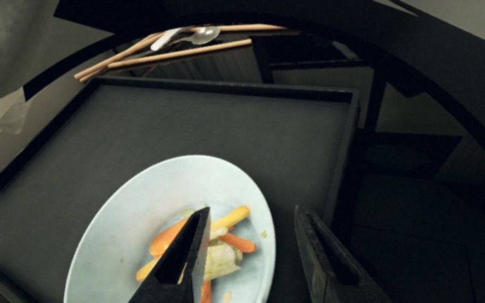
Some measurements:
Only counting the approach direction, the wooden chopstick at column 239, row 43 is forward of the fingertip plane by 0.237 meters.
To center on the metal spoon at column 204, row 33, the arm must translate left.
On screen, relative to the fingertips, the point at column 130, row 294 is lower.
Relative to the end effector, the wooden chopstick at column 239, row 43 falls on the left.
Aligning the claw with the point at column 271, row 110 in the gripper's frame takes 0.020 meters to the right and 0.036 meters up.
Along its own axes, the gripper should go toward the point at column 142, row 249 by 0.079 meters to the left and 0.050 meters down.
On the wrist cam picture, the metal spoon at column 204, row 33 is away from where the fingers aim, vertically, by 0.121 meters up.
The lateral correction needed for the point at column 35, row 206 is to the left.
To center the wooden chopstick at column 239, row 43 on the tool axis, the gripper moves 0.011 meters to the left and 0.104 meters up.
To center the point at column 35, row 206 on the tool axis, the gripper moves 0.215 meters to the left and 0.058 meters down.
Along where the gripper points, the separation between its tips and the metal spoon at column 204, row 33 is 0.288 meters.
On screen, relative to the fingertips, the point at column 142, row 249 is lower.
